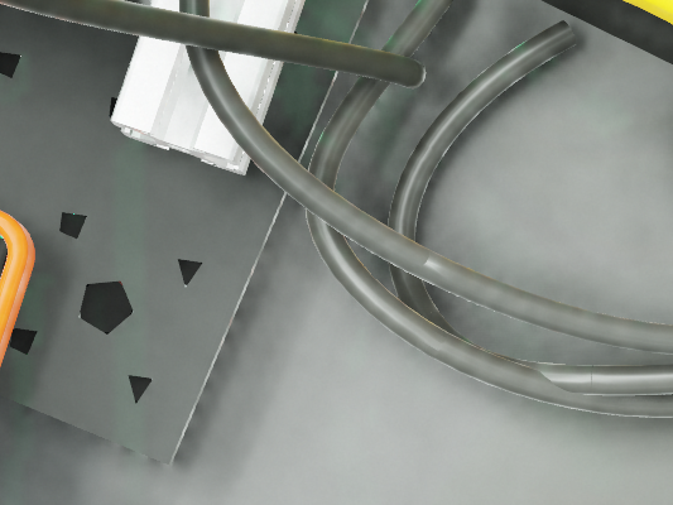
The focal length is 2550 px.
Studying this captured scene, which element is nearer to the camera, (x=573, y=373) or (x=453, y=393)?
(x=573, y=373)

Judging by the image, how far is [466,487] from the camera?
518 mm

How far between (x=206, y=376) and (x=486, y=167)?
7.2 cm

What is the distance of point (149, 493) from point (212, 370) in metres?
0.028

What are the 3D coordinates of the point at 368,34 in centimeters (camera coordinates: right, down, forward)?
(0.7, -4.5, 52.6)

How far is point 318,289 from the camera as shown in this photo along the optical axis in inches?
20.56

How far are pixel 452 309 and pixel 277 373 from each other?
38 millimetres

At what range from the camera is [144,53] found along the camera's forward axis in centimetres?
48.7

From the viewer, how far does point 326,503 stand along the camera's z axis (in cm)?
51.9

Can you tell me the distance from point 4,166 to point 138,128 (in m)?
0.040

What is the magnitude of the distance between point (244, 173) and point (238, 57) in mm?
29

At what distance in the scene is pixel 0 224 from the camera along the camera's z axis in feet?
1.642

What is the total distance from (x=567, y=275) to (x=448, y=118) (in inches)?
1.61

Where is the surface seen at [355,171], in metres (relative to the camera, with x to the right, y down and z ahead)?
(0.004, -0.017, 0.524)

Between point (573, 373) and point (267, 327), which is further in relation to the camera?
point (267, 327)

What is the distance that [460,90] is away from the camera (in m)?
0.524

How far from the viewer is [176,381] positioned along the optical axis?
0.507 meters

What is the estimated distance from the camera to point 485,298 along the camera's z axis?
1.555 ft

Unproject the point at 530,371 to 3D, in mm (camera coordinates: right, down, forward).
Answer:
(37, 23, 487)

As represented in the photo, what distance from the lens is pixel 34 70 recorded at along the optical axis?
0.514 meters
